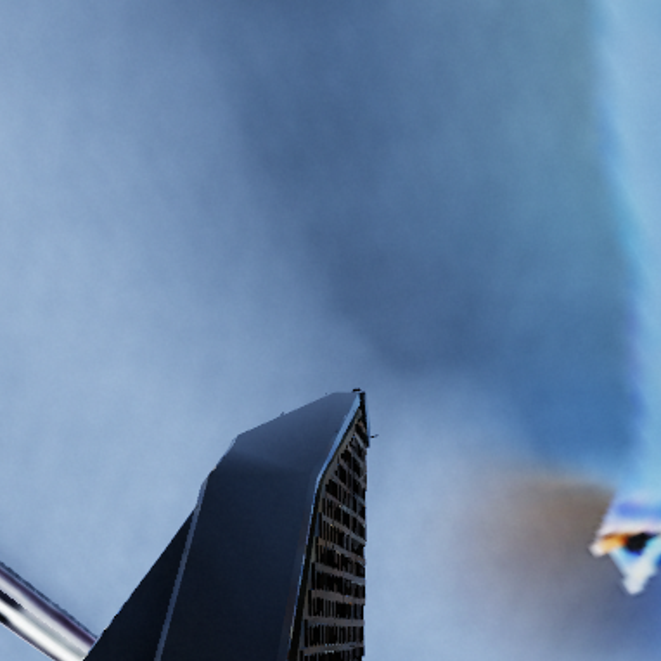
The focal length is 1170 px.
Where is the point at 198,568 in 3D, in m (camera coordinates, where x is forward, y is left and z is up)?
(0.068, 0.008, -0.014)

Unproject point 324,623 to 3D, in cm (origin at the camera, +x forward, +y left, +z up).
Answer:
(7.1, 0.0, -1.8)

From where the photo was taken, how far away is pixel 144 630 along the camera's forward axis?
0.07 metres

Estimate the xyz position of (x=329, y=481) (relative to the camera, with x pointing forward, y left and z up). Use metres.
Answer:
(0.078, 0.000, -0.010)

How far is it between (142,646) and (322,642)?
0.01 metres

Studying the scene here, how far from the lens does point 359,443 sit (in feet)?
0.32

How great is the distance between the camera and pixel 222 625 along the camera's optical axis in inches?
2.49

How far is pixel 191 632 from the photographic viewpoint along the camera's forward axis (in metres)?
0.06

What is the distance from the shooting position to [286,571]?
0.218 feet

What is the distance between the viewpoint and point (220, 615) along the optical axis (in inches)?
2.52

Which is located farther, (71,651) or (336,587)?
(71,651)

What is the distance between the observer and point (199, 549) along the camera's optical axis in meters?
0.07

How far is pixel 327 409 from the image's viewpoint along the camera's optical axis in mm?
95

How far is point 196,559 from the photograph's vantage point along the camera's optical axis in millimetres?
68

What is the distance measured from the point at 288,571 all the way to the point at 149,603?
1.3cm
